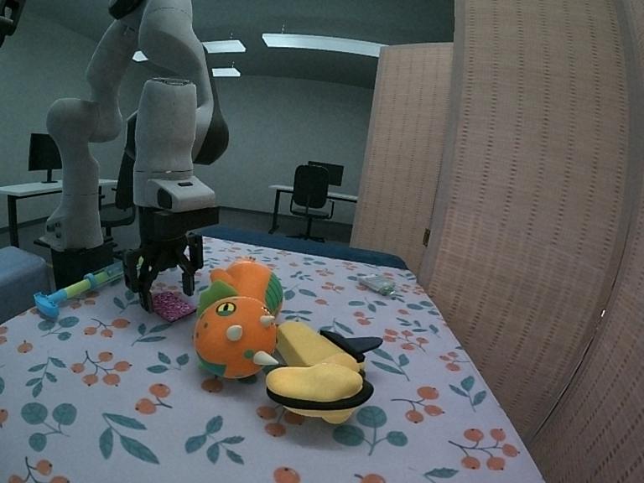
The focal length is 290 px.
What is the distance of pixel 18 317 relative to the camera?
0.251 meters

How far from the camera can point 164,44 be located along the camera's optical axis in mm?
375

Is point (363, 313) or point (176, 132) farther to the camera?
point (363, 313)

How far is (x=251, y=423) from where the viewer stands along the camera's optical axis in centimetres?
23.9

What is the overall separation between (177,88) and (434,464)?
511 mm

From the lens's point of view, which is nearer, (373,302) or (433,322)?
(433,322)

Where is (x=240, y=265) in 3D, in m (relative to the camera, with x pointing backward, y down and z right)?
(-0.384, 0.033, -0.113)

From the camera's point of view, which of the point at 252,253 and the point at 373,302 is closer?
the point at 373,302

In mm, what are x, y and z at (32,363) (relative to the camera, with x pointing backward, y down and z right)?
(-195, 148, -351)

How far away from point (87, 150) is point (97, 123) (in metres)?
0.075

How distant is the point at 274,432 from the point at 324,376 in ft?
0.272

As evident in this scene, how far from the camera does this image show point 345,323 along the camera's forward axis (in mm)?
480

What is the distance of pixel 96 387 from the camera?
21.5 cm

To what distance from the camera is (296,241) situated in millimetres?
1019

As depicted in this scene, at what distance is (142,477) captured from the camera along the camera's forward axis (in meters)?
0.143

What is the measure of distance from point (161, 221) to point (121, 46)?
0.559 metres

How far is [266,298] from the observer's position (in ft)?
1.161
